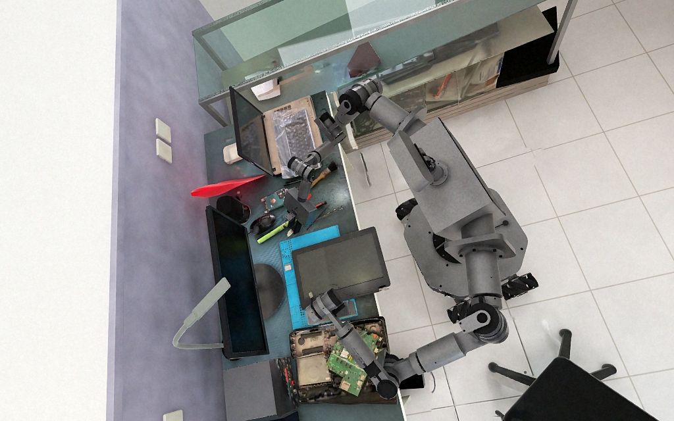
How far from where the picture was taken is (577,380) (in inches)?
57.89

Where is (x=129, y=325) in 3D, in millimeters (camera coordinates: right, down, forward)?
(-616, 344, 1092)

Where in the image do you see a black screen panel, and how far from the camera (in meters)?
(374,283), 1.387 meters

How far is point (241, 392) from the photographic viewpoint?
1.259 metres

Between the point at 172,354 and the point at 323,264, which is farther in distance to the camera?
the point at 323,264

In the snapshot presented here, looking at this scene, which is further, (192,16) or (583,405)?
(192,16)

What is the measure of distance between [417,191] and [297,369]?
0.874 metres

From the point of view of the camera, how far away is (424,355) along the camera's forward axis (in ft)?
3.253

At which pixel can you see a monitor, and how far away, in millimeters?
[263, 298], 1484 millimeters

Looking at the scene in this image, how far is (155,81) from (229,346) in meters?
1.182

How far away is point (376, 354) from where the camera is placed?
1300mm

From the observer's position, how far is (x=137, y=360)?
1.084m

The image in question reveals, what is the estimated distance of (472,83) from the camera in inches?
86.00

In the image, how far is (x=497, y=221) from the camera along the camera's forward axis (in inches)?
72.07

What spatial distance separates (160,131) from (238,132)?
32.1cm

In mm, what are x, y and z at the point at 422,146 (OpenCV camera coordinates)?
(244, -183, 1044)

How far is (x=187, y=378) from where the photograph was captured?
1262mm

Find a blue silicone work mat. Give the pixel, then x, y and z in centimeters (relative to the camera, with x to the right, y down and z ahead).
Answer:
[295,303], at (-16.6, 37.0, 145.9)

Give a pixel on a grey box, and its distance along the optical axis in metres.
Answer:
(268,377), 1.249 metres

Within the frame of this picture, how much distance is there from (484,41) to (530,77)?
386 mm

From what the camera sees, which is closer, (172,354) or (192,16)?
(172,354)

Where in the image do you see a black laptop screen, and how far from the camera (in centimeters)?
(341, 262), 145.0 centimeters

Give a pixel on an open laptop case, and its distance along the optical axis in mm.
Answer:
(319, 381), 1319 mm
